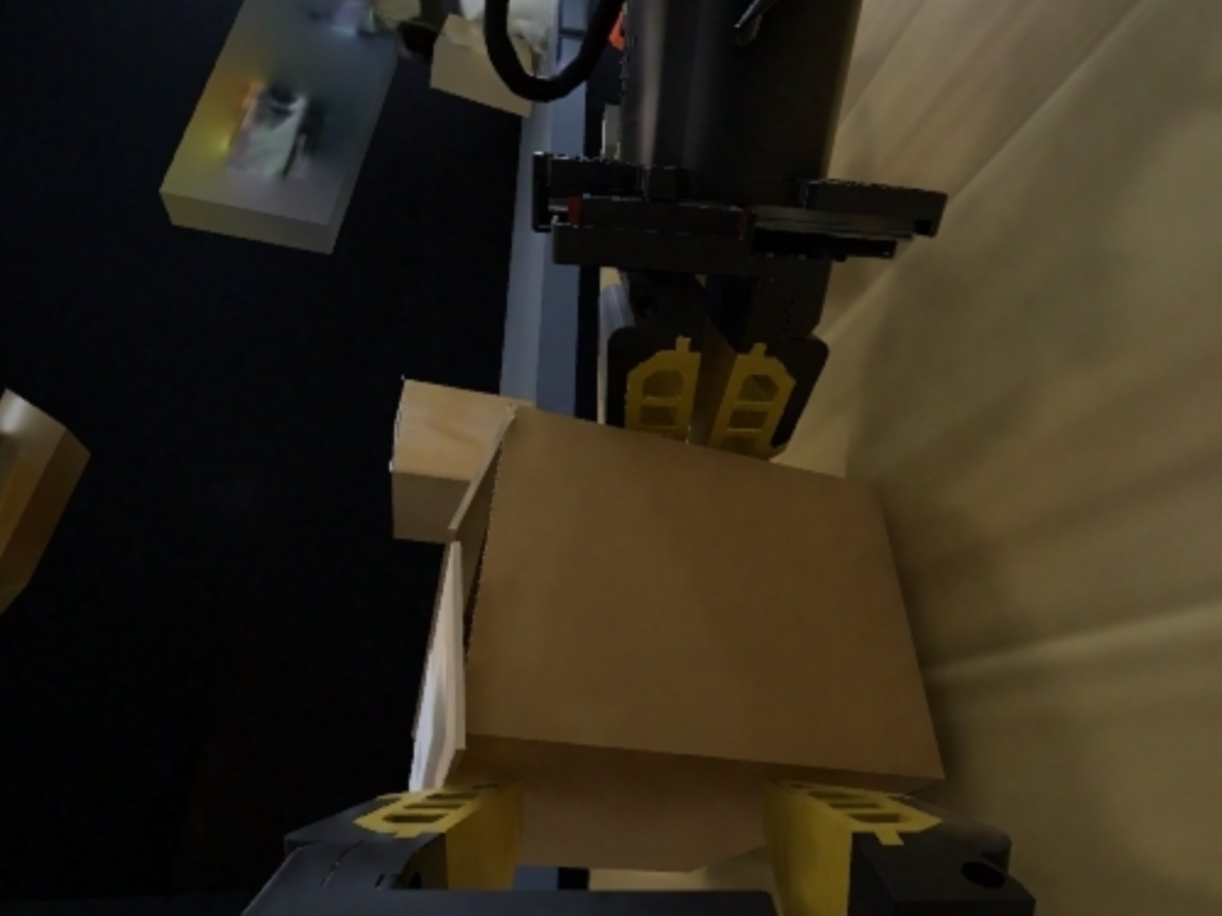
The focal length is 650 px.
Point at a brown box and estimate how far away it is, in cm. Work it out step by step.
Pixel: (667, 596)
Endpoints: (433, 619), (927, 707)
Size in the image = sqrt((927 - 433)^2 + (707 - 619)^2) = 502 px
Physical size: about 13.0 cm
Depth = focal length * physical size / size in the image = 650 * 13.0 / 502 = 16.8 cm
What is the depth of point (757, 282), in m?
0.162
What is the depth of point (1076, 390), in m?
0.151
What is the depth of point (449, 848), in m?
0.110
